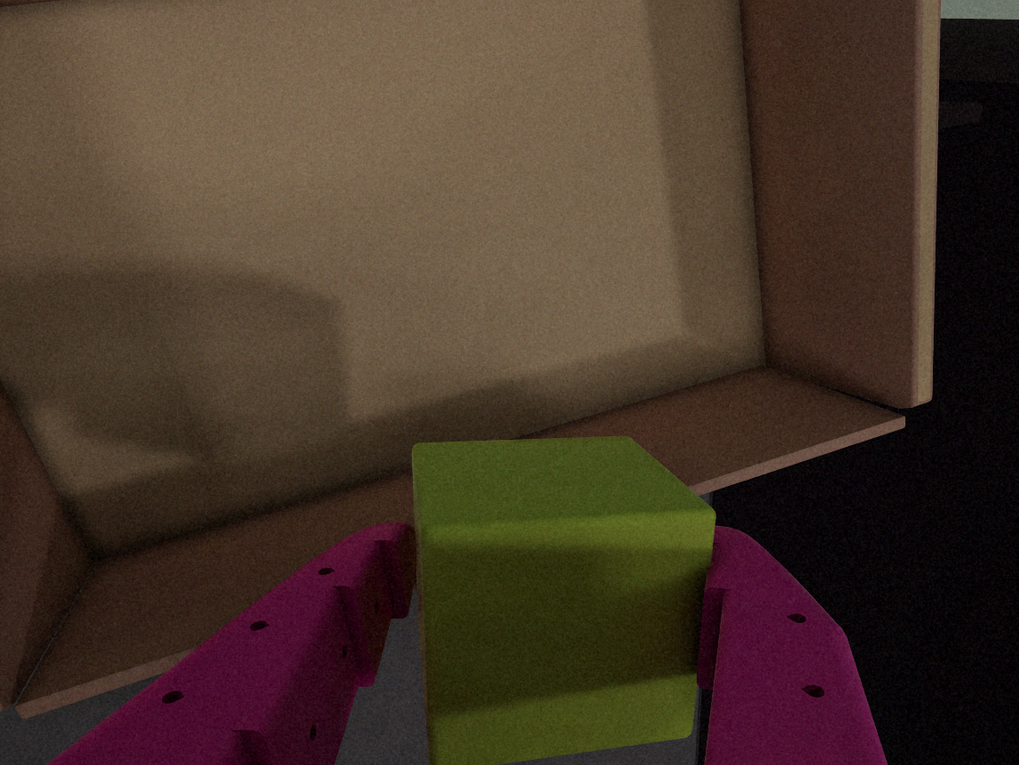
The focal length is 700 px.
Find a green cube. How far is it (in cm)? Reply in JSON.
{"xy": [587, 613], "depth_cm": 7.4}
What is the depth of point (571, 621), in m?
0.074
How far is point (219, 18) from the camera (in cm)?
12.0
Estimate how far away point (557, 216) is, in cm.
15.0
